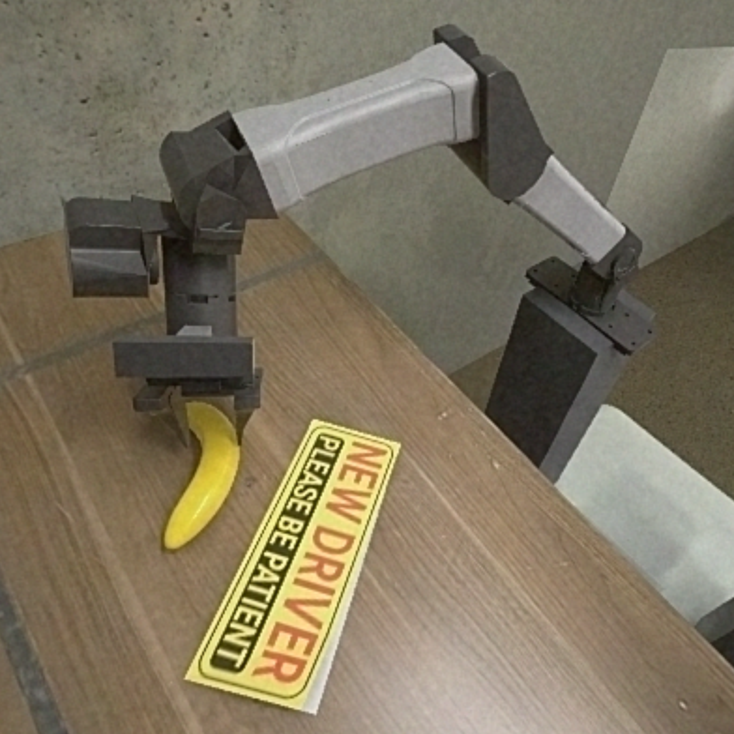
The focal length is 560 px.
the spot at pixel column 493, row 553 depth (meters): 0.54
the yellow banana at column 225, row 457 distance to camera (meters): 0.56
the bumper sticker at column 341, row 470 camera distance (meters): 0.59
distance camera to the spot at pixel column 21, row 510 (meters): 0.56
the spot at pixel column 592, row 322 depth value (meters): 0.75
